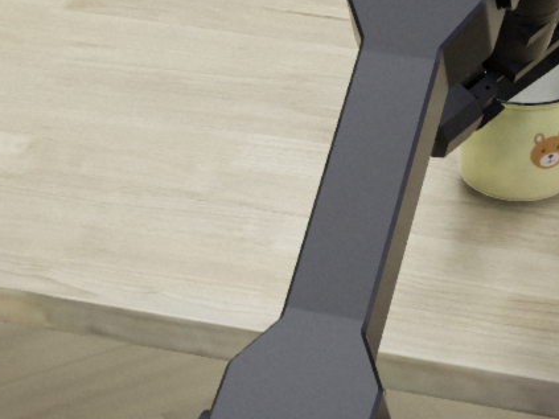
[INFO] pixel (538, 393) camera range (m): 1.26
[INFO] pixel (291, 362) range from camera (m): 0.84
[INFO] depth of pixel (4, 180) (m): 1.46
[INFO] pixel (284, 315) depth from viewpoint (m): 0.86
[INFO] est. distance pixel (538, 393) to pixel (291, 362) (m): 0.45
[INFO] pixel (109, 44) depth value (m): 1.63
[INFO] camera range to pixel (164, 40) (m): 1.64
